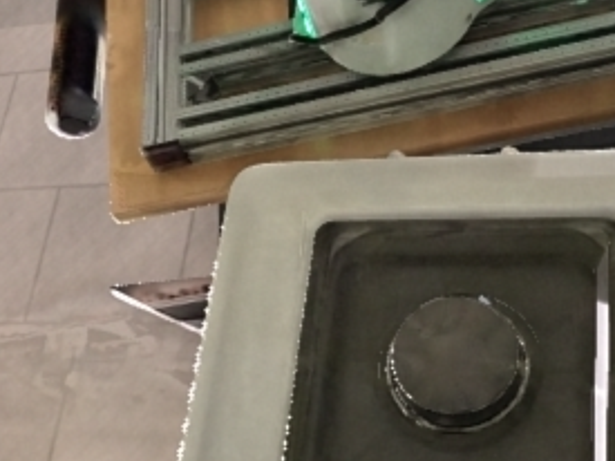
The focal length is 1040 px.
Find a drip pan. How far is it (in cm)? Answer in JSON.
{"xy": [329, 444], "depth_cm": 72.5}
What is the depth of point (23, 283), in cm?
201.4
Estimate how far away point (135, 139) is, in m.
1.028
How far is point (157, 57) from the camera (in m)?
1.014
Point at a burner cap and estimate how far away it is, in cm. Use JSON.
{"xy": [434, 370], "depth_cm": 69.2}
